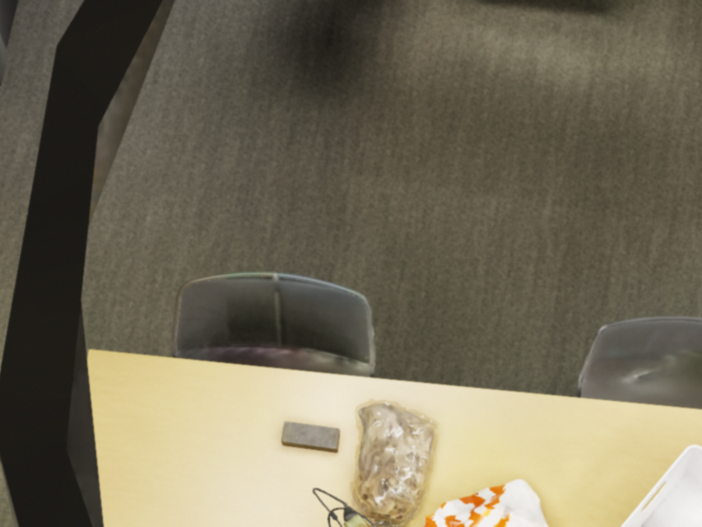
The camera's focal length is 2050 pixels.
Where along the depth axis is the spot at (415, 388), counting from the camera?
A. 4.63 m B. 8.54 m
A.
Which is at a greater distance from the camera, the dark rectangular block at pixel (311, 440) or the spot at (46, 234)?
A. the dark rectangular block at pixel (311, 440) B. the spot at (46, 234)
A.
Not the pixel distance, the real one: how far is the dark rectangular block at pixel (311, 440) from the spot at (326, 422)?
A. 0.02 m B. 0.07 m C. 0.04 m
B.
